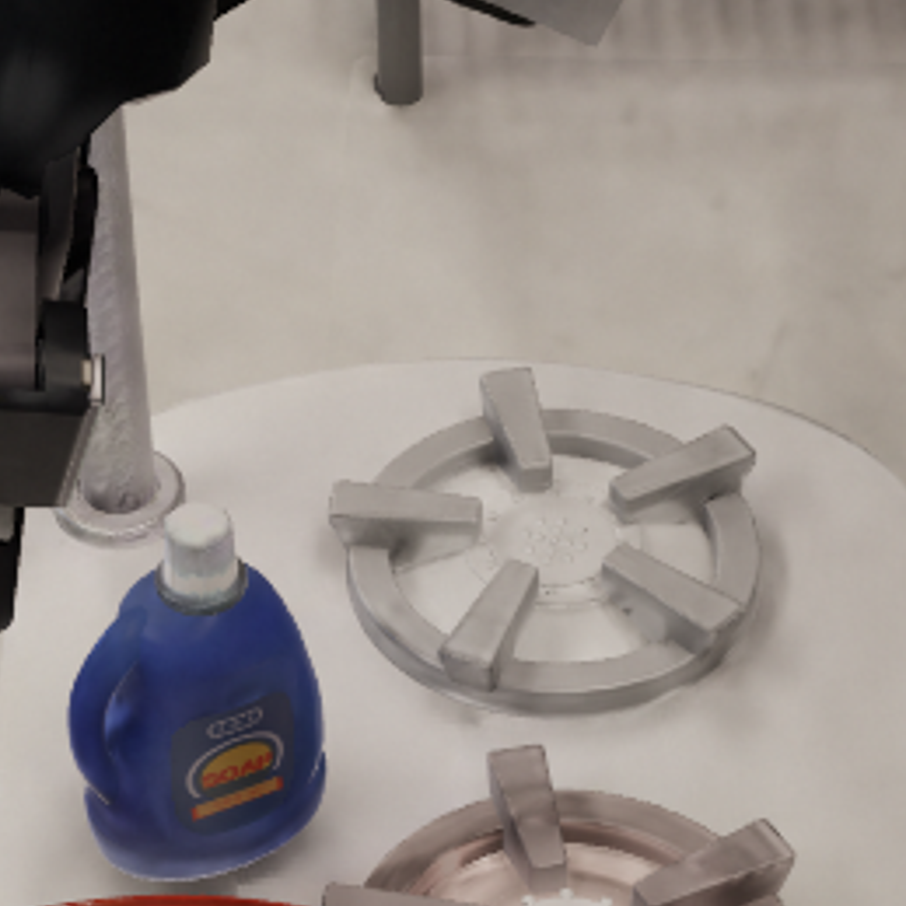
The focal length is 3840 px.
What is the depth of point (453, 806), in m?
1.16
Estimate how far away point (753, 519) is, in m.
1.23
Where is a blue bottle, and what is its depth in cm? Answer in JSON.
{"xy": [159, 683], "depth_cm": 108.8}
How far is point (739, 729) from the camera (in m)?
1.17
